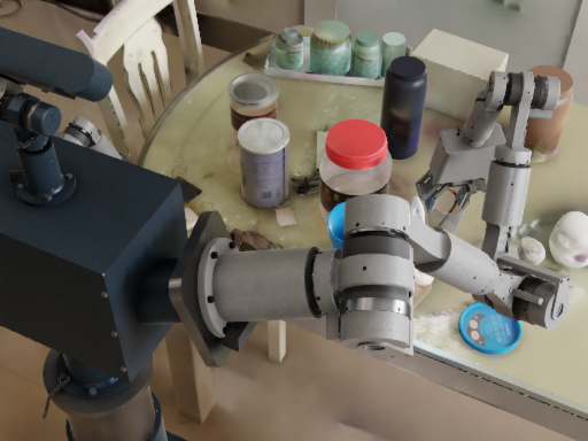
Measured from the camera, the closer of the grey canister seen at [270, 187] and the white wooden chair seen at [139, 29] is the grey canister.
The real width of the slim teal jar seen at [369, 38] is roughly 0.2 feet.
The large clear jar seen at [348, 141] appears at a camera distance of 5.4 feet.
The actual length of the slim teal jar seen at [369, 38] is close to 0.4 feet.
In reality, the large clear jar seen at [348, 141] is 0.4 feet wide.
